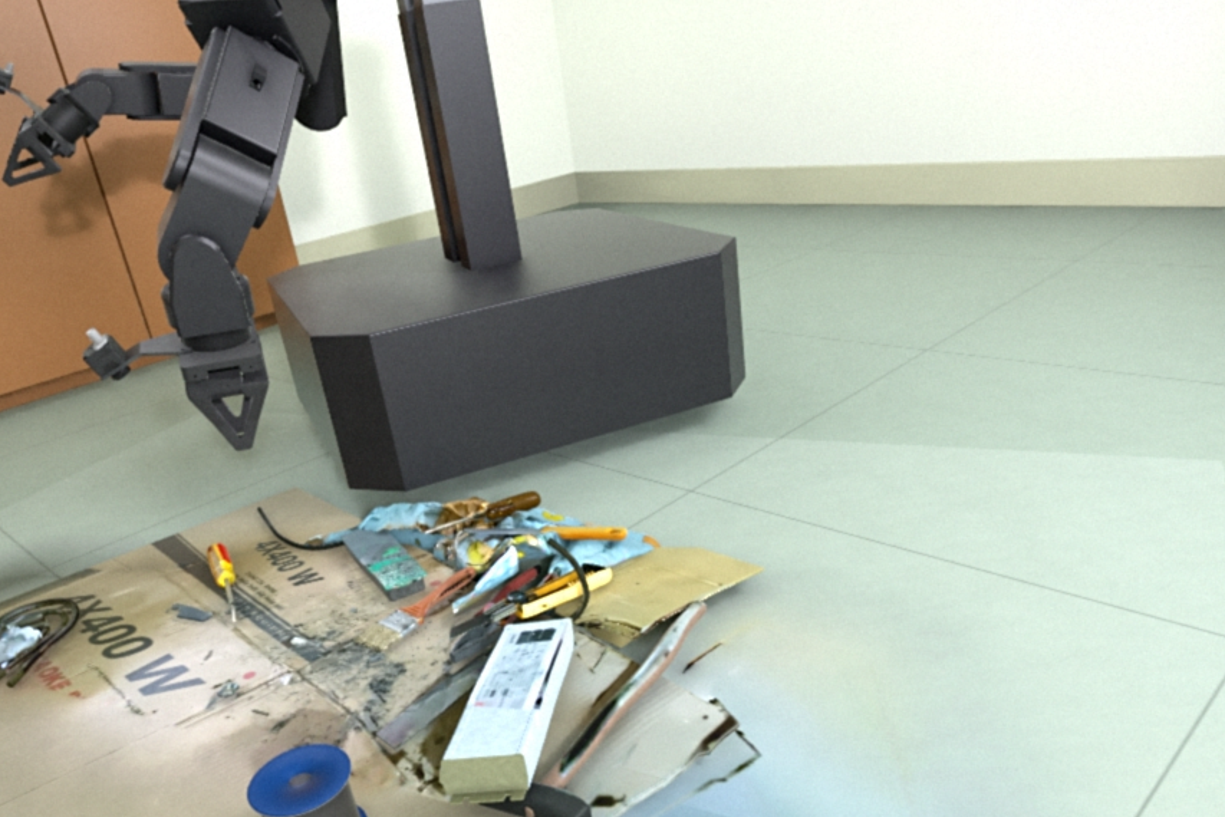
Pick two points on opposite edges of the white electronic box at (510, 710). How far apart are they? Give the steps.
Actual size ~ 6.9 cm
Opposite edges: (469, 697), (548, 723)
Apparent size = sqrt((548 - 469)**2 + (723 - 697)**2) = 83 px
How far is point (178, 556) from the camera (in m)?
1.242
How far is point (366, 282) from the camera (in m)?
1.453
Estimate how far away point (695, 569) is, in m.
1.004
